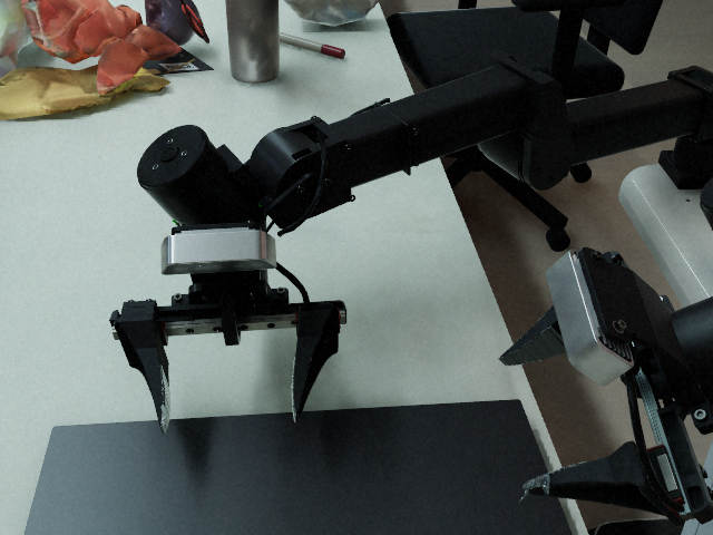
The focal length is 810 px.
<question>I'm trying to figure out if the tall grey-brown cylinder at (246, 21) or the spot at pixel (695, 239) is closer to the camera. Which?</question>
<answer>The spot at pixel (695, 239).</answer>
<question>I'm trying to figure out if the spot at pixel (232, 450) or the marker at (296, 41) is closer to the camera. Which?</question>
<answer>The spot at pixel (232, 450).</answer>
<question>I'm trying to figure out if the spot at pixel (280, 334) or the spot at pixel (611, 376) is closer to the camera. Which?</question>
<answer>The spot at pixel (611, 376).</answer>
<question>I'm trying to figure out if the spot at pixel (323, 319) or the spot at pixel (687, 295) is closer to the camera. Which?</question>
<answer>The spot at pixel (323, 319).</answer>
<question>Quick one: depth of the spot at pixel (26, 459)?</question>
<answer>Approximately 0.603m.</answer>
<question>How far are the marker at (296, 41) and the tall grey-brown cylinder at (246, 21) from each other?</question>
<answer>Approximately 0.174m.</answer>
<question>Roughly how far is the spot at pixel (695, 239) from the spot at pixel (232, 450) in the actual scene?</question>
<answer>Approximately 0.561m.</answer>
